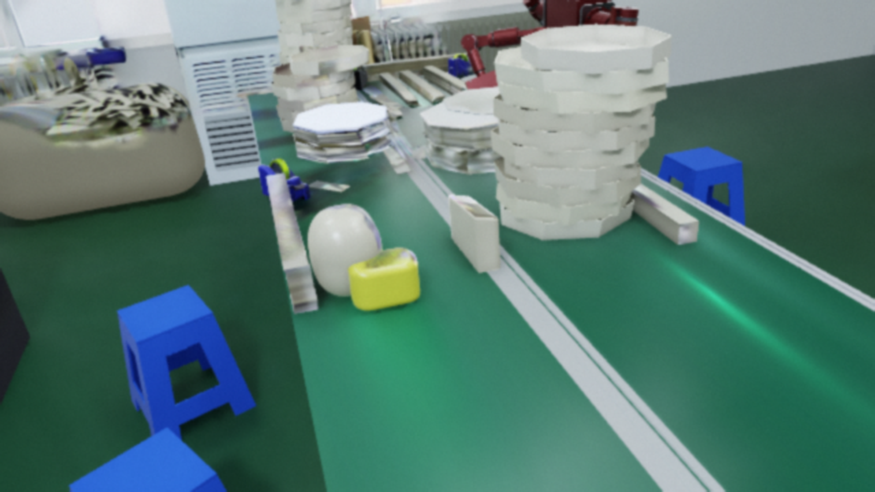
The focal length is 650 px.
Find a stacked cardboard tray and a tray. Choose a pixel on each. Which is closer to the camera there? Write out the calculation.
Stacked cardboard tray: at (574, 233), depth: about 171.3 cm
Tray: at (342, 52), depth: about 289.3 cm
Depths: 171.3 < 289.3
Answer: stacked cardboard tray
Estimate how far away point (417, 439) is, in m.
1.109
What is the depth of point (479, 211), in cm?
158.4
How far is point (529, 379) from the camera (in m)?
1.228
